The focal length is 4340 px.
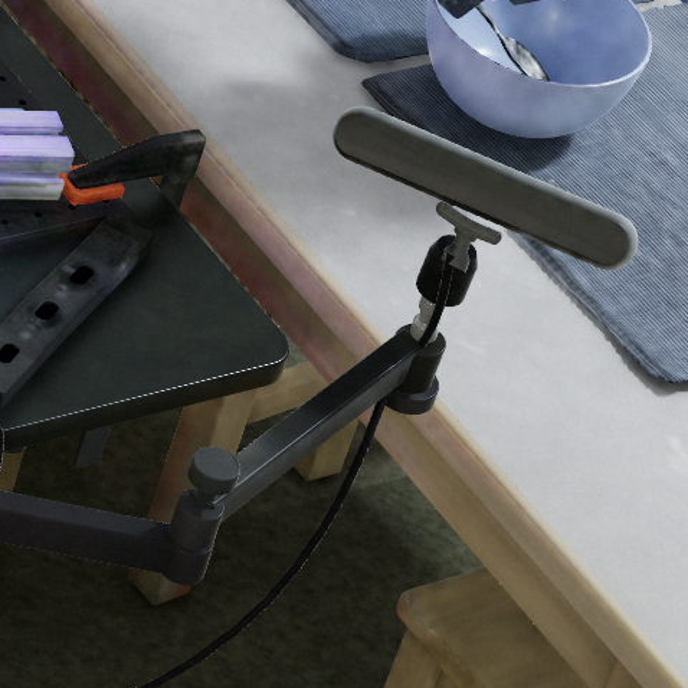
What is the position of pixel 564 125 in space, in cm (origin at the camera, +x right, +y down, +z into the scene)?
(14.3, -14.1, 281.1)

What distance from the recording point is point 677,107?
9.594 feet

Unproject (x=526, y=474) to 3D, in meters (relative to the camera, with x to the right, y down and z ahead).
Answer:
(0.108, 0.078, 2.590)

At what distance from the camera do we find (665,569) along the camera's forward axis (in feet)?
8.392

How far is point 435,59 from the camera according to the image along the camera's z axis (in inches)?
110.97

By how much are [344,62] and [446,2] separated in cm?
9.7

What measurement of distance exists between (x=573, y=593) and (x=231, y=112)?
43.5cm

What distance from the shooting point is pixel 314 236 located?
2711 mm

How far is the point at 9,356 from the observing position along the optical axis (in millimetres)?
2577

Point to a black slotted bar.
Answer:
[124,241]

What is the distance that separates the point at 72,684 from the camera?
344.5 cm

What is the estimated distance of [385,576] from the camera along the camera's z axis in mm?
3645

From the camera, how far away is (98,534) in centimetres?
218.2

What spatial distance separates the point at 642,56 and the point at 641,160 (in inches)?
2.81
